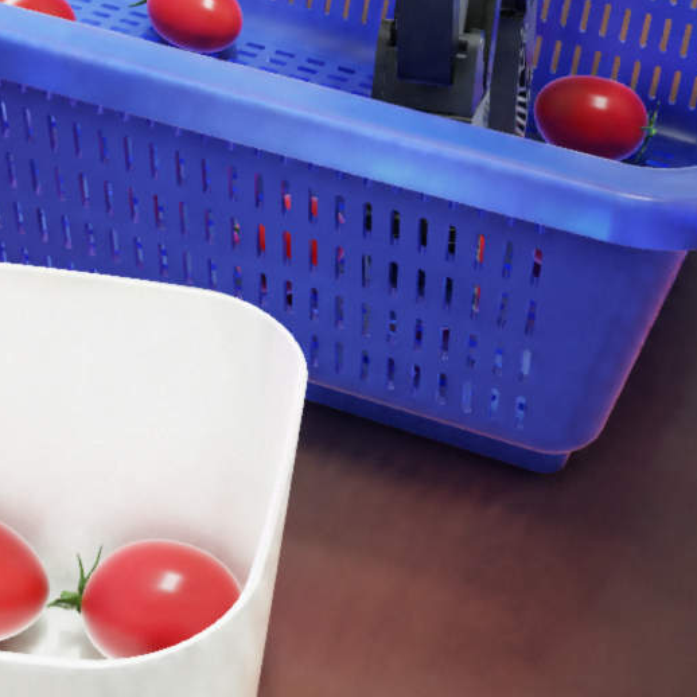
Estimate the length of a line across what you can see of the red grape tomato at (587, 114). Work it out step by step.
Real size ≈ 4.2 cm
Edges: (535, 101), (656, 131)
Size in the image = sqrt((656 - 535)^2 + (131 - 101)^2) = 125 px
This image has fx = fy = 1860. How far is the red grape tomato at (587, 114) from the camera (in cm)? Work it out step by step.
Distance from the camera = focal length * real size / size in the image = 1860 * 4.2 / 125 = 62.5 cm
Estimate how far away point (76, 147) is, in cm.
48.7
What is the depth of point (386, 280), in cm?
47.5
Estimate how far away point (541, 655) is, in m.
0.454
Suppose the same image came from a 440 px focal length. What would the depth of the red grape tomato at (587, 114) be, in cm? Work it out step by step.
Distance from the camera = focal length * real size / size in the image = 440 * 4.2 / 125 = 14.8 cm
